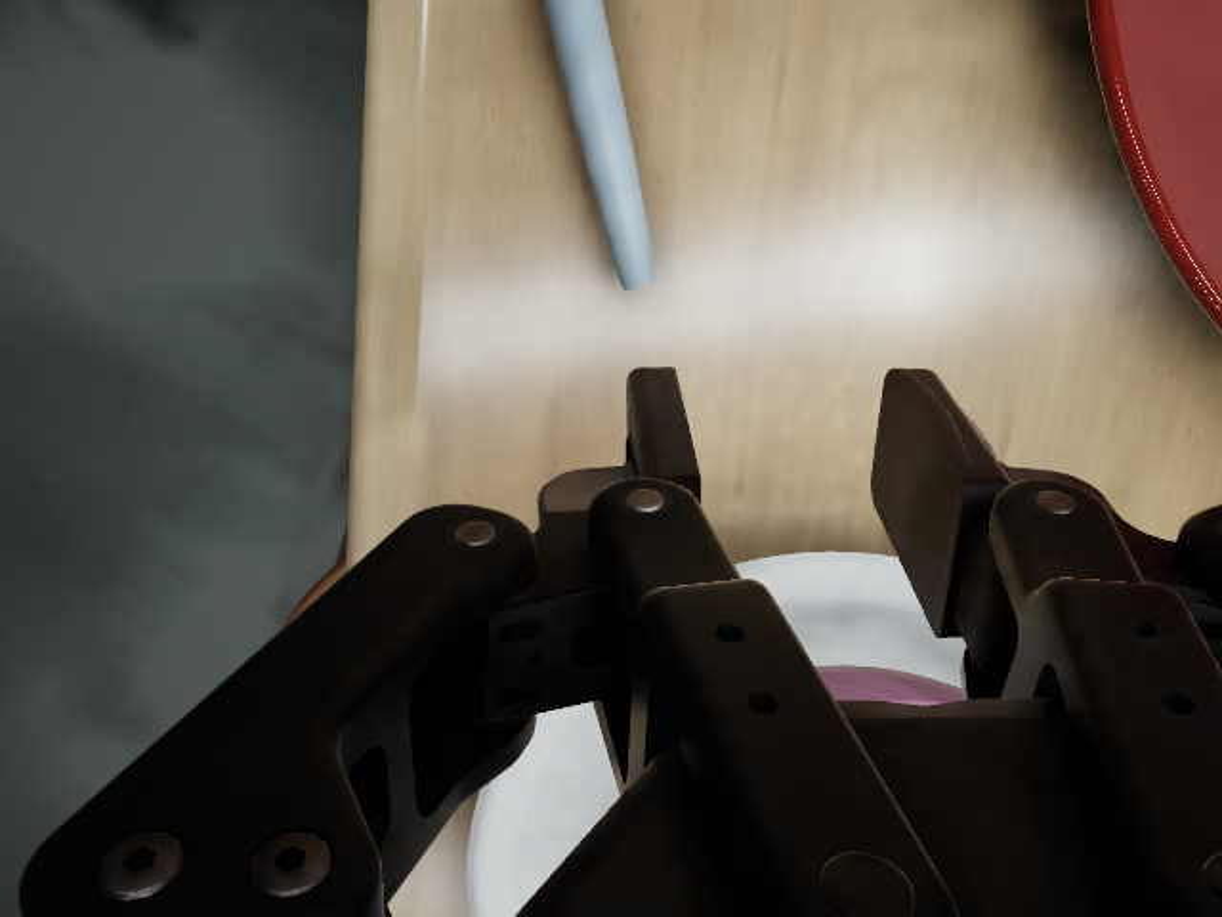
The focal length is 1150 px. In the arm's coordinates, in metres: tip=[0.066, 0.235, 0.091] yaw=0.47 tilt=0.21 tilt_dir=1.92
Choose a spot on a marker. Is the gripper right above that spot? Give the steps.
Marker: at (589, 41)
Going straight down, the gripper lands at: (695, 331)
Error right in the image ~ -0.024 m
Error up in the image ~ 0.059 m
Image right, in the arm's axes = (cos(yaw), sin(yaw)) = (cos(0.47), sin(0.47)) = (0.892, 0.453)
Image up, in the arm's axes = (-sin(yaw), cos(yaw)) = (-0.453, 0.892)
Move = error right * image right + error up * image up = -0.024 * (0.892, 0.453) + 0.059 * (-0.453, 0.892) = (-0.048, 0.042) m
Target = tip + move = (0.066, 0.235) + (-0.048, 0.042) = (0.018, 0.277) m
Length of the move = sqrt((-0.048)**2 + 0.042**2) = 0.064 m
Lined up (within 0.02 m)? 0.064 >= 0.02, so no
